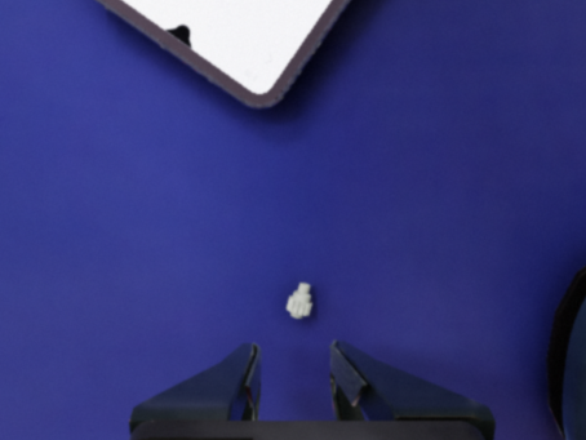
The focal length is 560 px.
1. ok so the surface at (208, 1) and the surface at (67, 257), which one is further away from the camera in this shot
the surface at (67, 257)
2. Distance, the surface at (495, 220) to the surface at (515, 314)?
0.042 metres
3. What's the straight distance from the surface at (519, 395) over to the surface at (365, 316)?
0.077 metres
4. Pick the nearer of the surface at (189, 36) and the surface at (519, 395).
the surface at (189, 36)
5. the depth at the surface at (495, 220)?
0.219 metres
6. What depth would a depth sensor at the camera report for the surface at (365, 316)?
0.230 metres
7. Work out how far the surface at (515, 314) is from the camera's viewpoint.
0.232 metres
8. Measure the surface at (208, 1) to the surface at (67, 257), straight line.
0.112 metres
